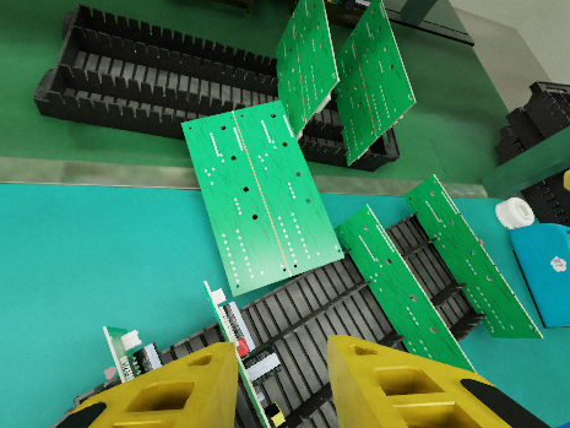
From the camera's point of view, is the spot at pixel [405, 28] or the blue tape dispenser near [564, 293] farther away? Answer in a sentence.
The spot at pixel [405, 28] is the more distant one.

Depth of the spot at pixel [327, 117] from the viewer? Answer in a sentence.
It's 45.3 cm away.

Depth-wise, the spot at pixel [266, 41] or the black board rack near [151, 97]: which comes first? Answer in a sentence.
That would be the black board rack near [151, 97].

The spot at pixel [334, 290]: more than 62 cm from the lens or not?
no

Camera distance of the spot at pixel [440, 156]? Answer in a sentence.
It's 52.6 cm away.

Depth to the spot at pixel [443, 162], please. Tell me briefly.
Estimated at 52.1 cm.

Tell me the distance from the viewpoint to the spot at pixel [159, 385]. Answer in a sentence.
That's 6.5 cm.

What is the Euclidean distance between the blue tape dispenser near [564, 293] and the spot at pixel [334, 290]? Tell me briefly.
Around 33.1 cm, point to point.

